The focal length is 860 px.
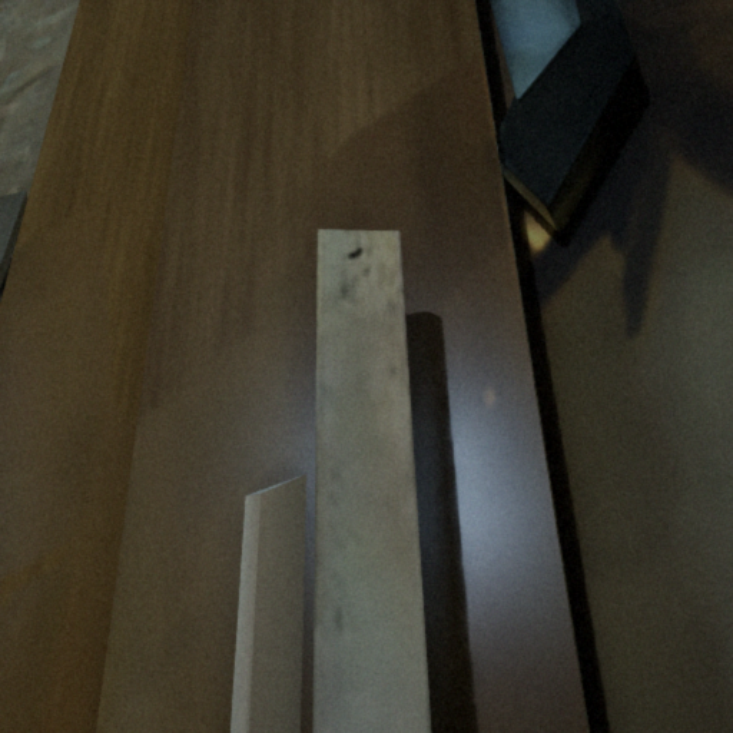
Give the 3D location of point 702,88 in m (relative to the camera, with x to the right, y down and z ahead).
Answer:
(0.099, -0.082, 0.255)

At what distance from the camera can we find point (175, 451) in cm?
22.6

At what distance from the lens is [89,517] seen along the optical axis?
249 millimetres

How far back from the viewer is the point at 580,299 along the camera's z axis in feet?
0.785

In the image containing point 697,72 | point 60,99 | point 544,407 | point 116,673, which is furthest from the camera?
point 60,99

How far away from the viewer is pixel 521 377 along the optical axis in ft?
0.689

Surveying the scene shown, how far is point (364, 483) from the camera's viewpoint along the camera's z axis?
0.176 m

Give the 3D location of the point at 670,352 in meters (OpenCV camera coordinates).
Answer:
(0.077, -0.003, 0.219)

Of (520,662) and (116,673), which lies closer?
(520,662)

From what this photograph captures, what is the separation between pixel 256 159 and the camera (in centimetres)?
27.6

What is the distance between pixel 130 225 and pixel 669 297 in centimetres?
18.7

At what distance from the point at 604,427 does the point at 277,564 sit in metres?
0.089

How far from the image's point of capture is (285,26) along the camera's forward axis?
0.309m

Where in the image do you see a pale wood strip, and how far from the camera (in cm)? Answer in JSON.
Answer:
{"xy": [360, 403], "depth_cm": 18.6}

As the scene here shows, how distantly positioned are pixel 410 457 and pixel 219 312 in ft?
0.301

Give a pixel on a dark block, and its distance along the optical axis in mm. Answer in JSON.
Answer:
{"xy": [597, 92], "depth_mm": 253}

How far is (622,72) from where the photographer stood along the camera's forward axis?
253 millimetres

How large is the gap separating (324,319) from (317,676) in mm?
78
